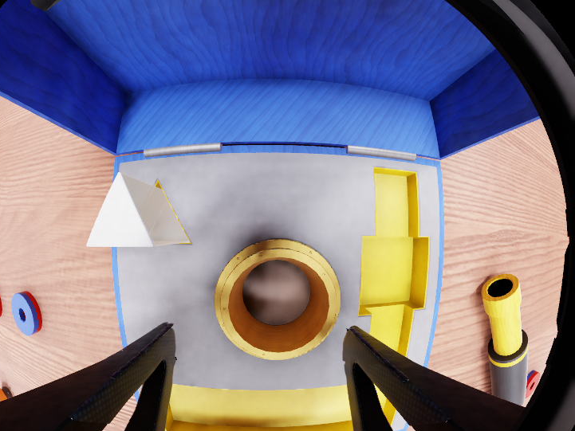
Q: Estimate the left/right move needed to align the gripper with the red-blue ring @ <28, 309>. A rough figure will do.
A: About 19 centimetres to the left, I think.
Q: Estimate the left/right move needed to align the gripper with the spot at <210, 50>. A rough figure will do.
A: About 2 centimetres to the left, I think.
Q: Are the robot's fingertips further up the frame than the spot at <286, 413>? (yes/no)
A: Yes.
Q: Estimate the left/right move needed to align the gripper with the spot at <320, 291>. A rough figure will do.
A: About 3 centimetres to the right, I think.
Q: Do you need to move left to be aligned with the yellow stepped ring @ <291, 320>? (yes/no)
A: no
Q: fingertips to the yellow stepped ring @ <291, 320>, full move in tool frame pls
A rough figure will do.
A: The hand-frame displacement from the fingertips to the yellow stepped ring @ <291, 320> is 2 centimetres to the right, 2 centimetres down and 3 centimetres forward.
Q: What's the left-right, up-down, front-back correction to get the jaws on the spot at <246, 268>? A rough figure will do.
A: Roughly 1 centimetre to the left, 2 centimetres up and 2 centimetres forward.
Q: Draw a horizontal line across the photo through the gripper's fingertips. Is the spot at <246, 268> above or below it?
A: The spot at <246, 268> appears above the gripper's fingertips in the photo.
